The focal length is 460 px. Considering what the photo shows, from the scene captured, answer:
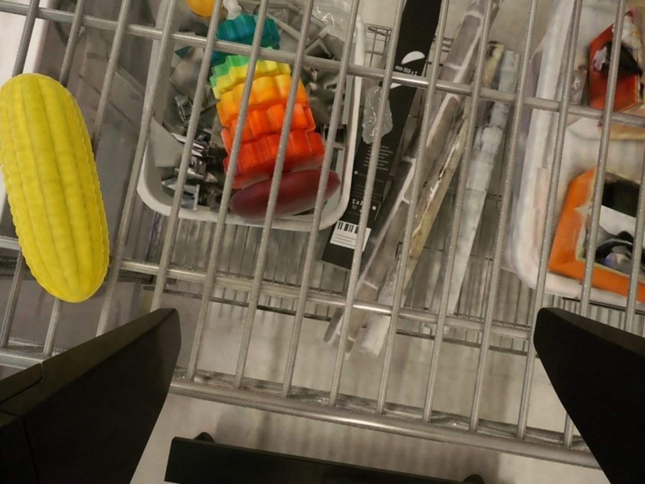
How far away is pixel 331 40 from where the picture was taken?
0.69 meters

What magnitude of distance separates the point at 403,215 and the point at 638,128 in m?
0.34

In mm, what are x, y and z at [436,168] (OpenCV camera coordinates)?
(189, -121, 752)

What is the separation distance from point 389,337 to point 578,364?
4.03 inches

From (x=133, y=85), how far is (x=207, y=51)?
1.762 ft

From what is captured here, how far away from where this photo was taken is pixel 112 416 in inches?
3.10

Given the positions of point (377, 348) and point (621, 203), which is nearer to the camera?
point (621, 203)

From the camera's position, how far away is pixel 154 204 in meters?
0.65

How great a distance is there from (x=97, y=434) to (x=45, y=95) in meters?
0.15

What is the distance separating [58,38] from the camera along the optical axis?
0.52 m

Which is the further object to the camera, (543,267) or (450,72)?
(450,72)

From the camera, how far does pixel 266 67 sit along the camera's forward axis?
58.5 centimetres

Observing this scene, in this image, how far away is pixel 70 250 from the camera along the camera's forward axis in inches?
6.59

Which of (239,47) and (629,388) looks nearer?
(629,388)

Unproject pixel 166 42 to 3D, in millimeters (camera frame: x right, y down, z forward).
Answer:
(-69, -88, 201)

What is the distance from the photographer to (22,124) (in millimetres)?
168

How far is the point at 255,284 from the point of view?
192 mm
